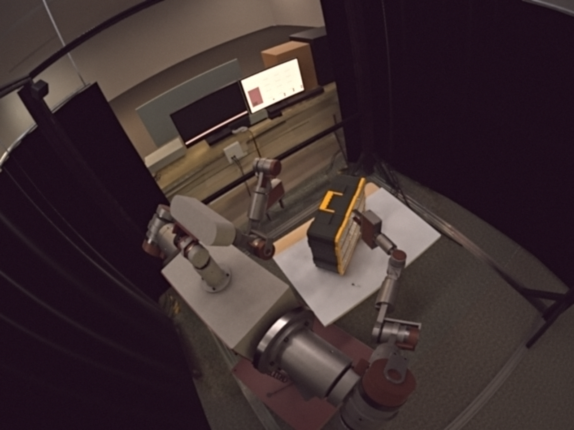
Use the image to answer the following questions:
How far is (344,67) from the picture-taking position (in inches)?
75.53

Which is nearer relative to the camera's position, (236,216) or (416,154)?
(416,154)

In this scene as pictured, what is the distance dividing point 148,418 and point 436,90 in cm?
263.1

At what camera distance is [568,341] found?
3.473 ft

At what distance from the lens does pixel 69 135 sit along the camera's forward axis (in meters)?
1.170

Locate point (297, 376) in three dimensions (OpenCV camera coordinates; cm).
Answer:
(2.1, 30.4, 46.0)

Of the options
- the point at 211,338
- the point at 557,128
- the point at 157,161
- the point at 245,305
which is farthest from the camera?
the point at 157,161

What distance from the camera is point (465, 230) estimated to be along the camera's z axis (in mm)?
1924

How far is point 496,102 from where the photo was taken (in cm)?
129.2

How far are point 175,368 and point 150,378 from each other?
37.1cm

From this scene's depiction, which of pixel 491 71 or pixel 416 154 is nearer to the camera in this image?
pixel 491 71

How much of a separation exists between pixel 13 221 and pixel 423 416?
230.9cm

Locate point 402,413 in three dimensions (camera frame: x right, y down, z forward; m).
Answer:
(0.677, 1.171, 1.229)

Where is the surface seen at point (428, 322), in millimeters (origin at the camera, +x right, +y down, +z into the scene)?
(930, 711, 1560)

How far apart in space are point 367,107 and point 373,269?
1354mm

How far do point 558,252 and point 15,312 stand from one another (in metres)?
3.003

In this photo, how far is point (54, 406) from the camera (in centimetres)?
50.3

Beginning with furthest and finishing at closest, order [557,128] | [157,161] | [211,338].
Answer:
[157,161]
[211,338]
[557,128]

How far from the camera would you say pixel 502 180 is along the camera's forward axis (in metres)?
1.550

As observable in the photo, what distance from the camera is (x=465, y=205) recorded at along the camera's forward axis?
2.011 m

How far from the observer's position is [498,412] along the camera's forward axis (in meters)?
1.010

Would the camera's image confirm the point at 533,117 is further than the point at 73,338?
Yes

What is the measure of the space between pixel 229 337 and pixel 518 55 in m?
1.888
